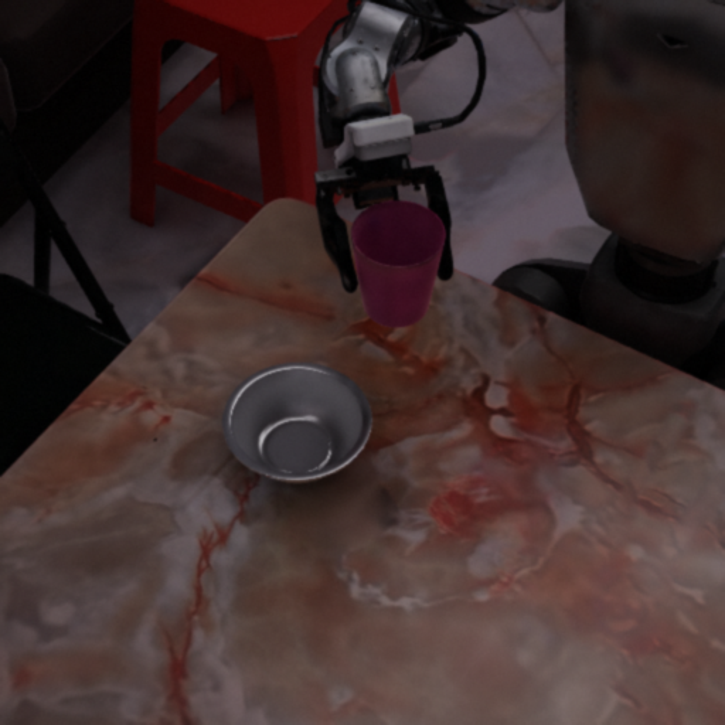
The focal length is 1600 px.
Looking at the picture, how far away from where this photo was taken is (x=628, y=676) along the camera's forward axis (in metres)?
1.249

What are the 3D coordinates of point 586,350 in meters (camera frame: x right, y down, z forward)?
(0.205, -0.011, 1.467)

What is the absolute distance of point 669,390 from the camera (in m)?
1.438

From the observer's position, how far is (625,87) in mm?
1288

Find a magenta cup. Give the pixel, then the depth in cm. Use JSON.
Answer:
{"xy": [398, 279], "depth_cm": 125.2}

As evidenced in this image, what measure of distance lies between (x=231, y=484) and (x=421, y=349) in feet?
0.742

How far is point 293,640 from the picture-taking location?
4.151 ft

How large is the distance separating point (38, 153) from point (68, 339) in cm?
73.1

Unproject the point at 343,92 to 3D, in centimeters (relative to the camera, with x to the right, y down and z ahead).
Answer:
(-1.6, -22.1, 131.4)

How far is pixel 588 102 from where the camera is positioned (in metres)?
1.334

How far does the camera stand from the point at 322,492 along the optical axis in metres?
1.359

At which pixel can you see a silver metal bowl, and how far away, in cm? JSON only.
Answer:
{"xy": [302, 409], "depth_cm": 140.9}

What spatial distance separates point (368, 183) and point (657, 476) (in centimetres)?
35.6

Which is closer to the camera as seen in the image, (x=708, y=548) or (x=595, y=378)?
(x=708, y=548)

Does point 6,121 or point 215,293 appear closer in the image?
point 215,293

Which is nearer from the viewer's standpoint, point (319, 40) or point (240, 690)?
point (240, 690)

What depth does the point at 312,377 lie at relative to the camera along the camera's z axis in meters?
1.394

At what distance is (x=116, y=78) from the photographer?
2.668m

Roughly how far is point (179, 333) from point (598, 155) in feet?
1.352
